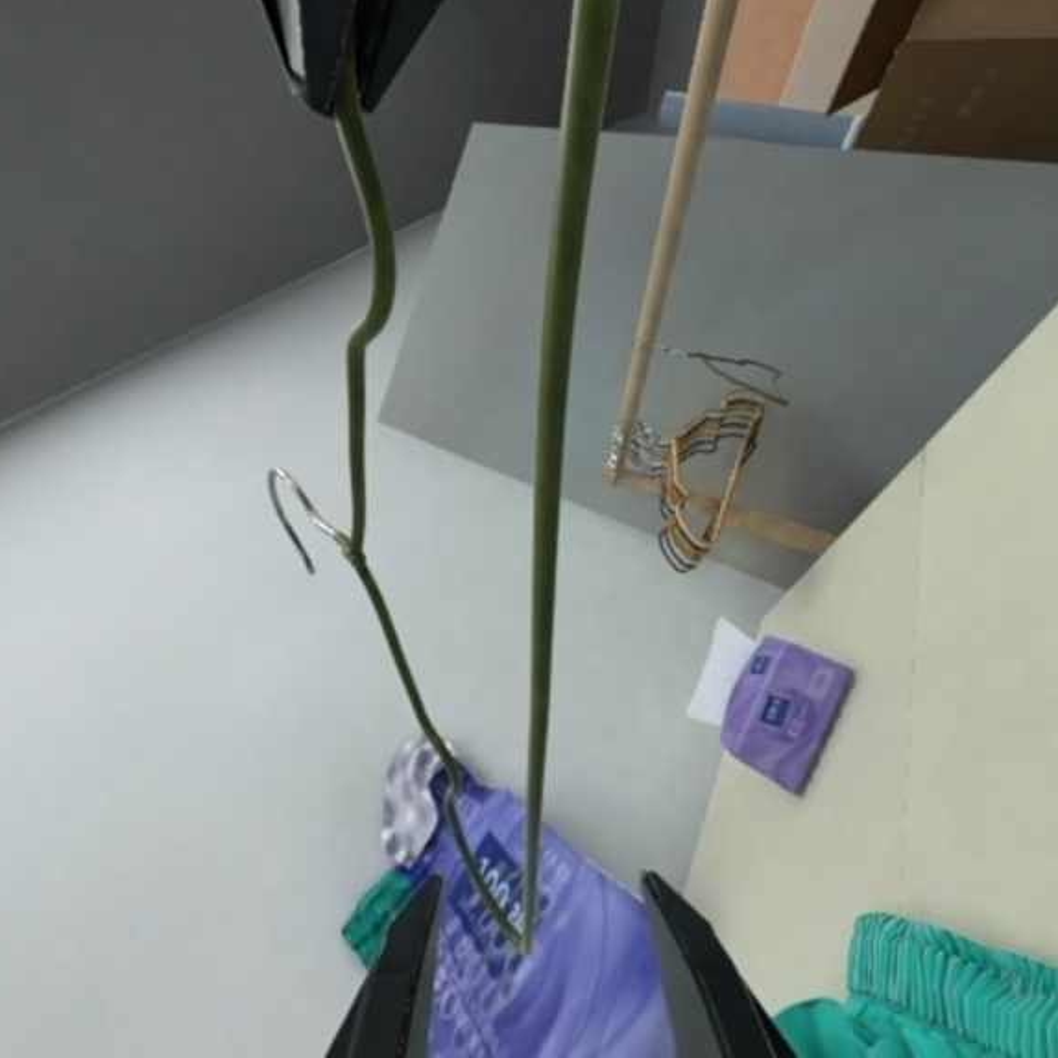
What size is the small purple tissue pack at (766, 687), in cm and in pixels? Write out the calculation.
Physical size ≈ 11.8 cm
Endpoints: (734, 757), (788, 641)
Apparent size = sqrt((788 - 734)^2 + (757 - 641)^2) = 128 px
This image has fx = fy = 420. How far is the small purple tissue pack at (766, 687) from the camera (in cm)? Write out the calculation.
Distance = focal length * physical size / apparent size = 420 * 11.8 / 128 = 38.7 cm
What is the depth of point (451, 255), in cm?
106.1
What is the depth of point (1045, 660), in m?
0.204
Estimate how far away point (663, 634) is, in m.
0.741
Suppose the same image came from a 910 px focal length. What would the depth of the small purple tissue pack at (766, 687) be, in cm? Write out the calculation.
Distance = focal length * physical size / apparent size = 910 * 11.8 / 128 = 83.9 cm
